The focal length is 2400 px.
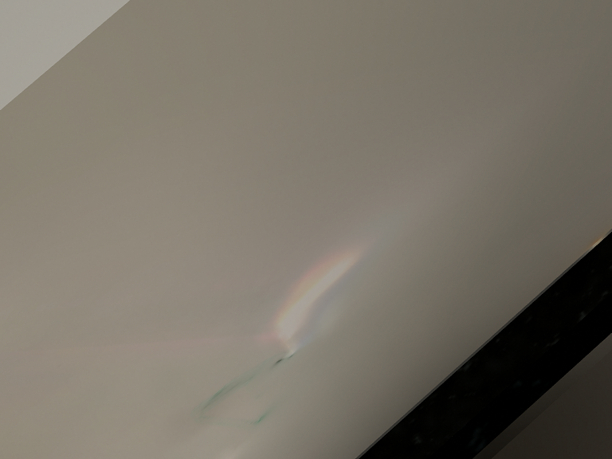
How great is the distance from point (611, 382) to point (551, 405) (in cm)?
7.8

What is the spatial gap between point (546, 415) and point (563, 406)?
23 mm

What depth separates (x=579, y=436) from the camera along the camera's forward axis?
263.8 cm

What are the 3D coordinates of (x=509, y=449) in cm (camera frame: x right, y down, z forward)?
(22.0, 23.8, 259.9)

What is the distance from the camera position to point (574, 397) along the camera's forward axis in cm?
261.5

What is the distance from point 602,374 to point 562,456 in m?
0.100

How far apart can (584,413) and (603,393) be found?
3.0 centimetres

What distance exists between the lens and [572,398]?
2615 mm

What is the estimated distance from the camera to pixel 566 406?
2.615m

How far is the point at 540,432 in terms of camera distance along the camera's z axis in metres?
2.611

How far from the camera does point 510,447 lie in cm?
259.9

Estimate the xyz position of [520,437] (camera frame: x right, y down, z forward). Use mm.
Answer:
(233, 226, 2601)

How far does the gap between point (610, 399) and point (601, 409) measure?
0.047 feet

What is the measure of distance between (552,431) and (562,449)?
0.098 feet

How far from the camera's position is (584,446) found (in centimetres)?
264.7

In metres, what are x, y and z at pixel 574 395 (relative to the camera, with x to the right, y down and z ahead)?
(0.292, 0.181, 2.614)

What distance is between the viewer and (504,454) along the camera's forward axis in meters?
2.599

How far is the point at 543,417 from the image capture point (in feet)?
8.547
